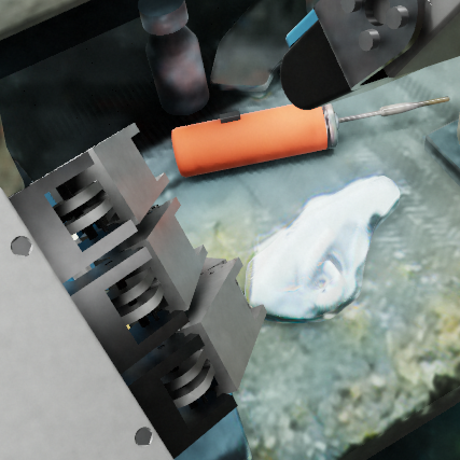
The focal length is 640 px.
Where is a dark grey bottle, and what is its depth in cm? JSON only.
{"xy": [163, 52], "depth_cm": 48.1}
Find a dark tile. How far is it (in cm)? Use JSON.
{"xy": [458, 166], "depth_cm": 44.3}
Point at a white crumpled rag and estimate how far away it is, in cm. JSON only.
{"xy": [302, 288], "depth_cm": 39.5}
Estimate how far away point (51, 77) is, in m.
0.584
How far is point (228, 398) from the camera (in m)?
0.196
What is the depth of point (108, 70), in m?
0.578
